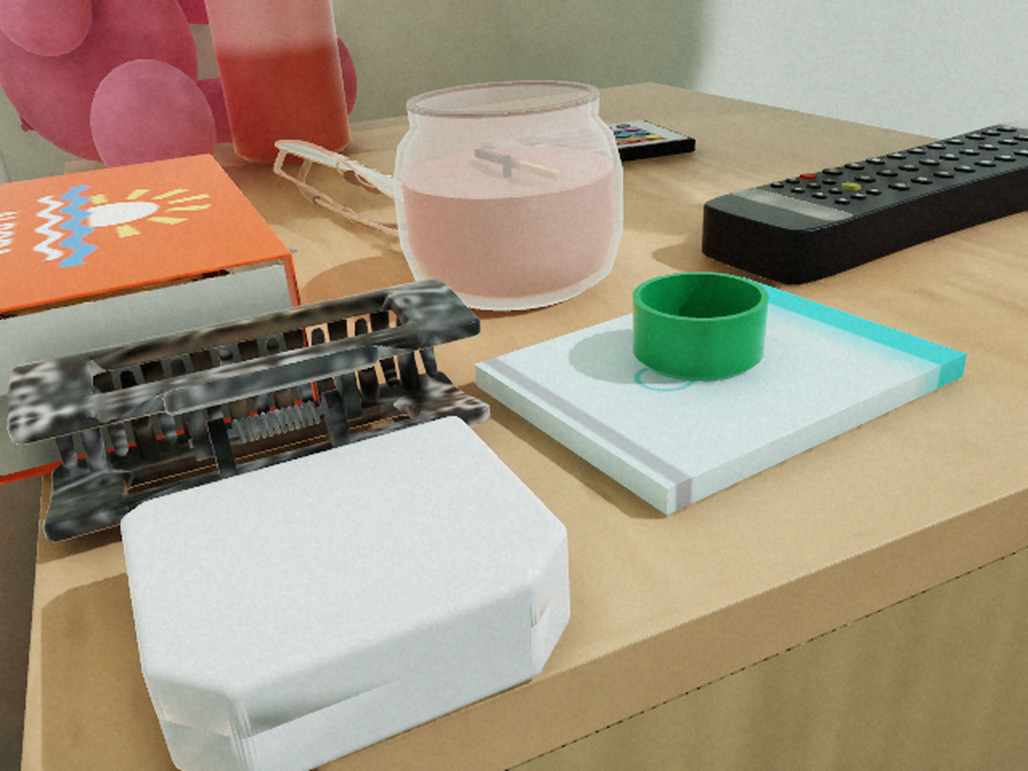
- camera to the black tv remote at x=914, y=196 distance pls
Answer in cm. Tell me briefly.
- Roughly 27.1 centimeters.
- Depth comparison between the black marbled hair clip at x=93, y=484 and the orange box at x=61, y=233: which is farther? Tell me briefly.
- The more distant is the orange box.
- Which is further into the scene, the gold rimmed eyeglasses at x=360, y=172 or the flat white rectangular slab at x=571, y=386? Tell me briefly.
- My answer is the gold rimmed eyeglasses.
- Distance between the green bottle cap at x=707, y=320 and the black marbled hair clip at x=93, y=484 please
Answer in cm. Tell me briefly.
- Straight line: 13.0 centimeters.
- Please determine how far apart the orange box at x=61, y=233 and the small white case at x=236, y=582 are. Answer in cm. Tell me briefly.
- They're about 13.6 centimeters apart.
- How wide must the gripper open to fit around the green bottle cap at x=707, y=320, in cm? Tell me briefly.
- About 2.9 centimeters.
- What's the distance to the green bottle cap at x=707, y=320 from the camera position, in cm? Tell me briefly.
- Looks like 18.4 centimeters.
